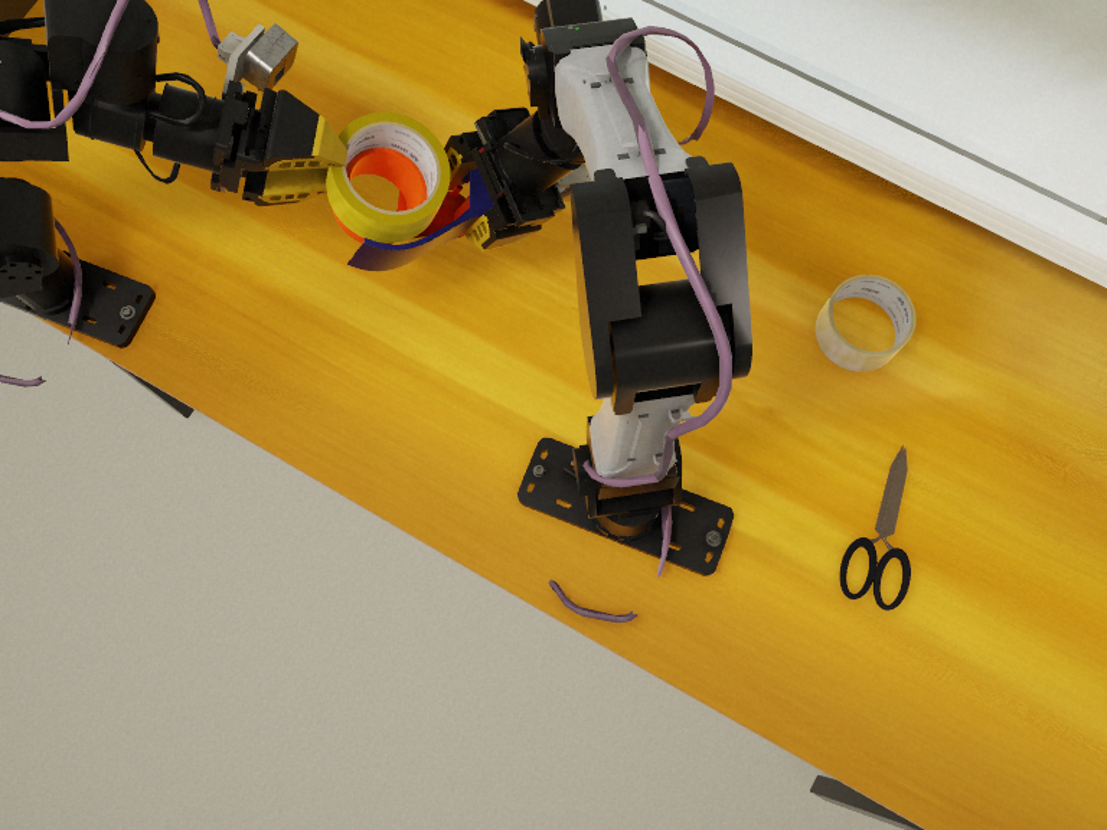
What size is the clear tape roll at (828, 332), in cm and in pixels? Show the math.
Real span ≈ 9.6 cm
Opposite edges: (829, 358), (900, 286)
Span in the image = √((900 − 829)² + (358 − 286)²) = 101 px
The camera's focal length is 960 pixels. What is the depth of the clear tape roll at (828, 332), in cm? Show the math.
Distance from the camera = focal length × real span ÷ span in the image = 960 × 9.6 ÷ 101 = 91.2 cm
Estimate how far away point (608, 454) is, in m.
0.729
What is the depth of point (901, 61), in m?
0.887
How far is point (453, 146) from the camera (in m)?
0.840
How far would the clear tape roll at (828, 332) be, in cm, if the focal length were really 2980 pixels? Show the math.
Distance from the camera = focal length × real span ÷ span in the image = 2980 × 9.6 ÷ 101 = 283.2 cm
